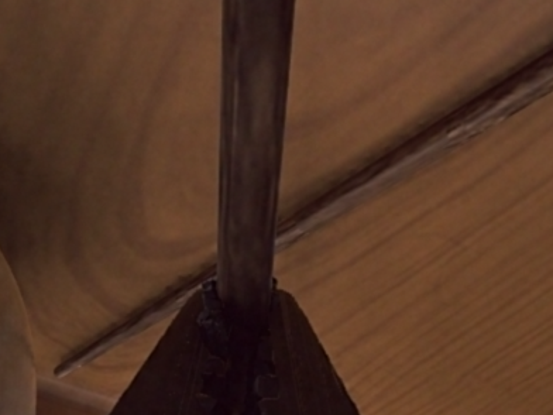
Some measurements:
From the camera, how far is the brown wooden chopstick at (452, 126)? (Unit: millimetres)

approximately 166 millimeters

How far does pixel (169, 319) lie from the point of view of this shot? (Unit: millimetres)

approximately 225 millimeters

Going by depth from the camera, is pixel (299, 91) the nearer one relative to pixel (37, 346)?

yes

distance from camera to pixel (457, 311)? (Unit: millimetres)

approximately 218 millimeters

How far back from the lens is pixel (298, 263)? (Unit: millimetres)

approximately 206 millimeters

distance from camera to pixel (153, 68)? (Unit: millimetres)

approximately 163 millimeters

